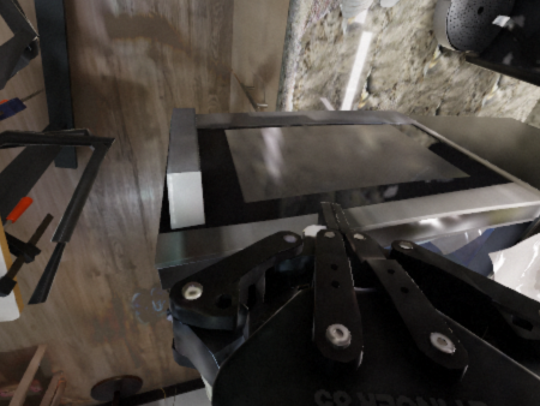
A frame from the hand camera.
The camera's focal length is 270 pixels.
Must the jaws be moved left so they line up with the spot at (x=228, y=129)?
Answer: Yes
Which way, up or down in its own camera frame, should the end effector shift to point directly at the spot at (x=228, y=129)? Use a full sentence.
Answer: For the fingers to point right at the spot at (x=228, y=129), the wrist-cam view says move up.
What's the remaining forward stroke to the spot at (x=228, y=129)? Use a full sentence.
Answer: In the pointing direction, the distance still to close between the jaws and the spot at (x=228, y=129) is 20.2 cm.
